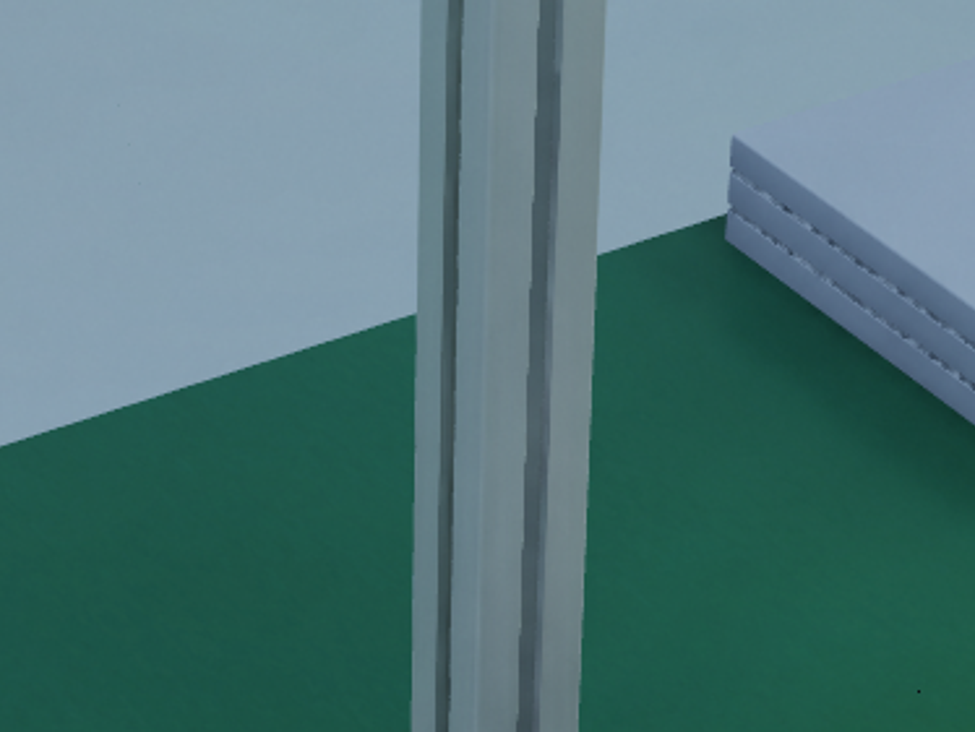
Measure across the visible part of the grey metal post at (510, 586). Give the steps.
Physical size ≈ 5.8 cm
Edge pixels: (412, 583), (583, 589)
Size in pixels = √((583 − 412)² + (589 − 583)²) = 171 px
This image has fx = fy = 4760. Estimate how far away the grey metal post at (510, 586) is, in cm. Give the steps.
Depth = focal length × physical size ÷ size in pixels = 4760 × 5.8 ÷ 171 = 161.5 cm
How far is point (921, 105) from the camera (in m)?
2.381
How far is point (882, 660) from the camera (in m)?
2.111
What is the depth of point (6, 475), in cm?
224.3
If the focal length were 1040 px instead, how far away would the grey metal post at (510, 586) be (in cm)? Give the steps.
Depth = focal length × physical size ÷ size in pixels = 1040 × 5.8 ÷ 171 = 35.3 cm
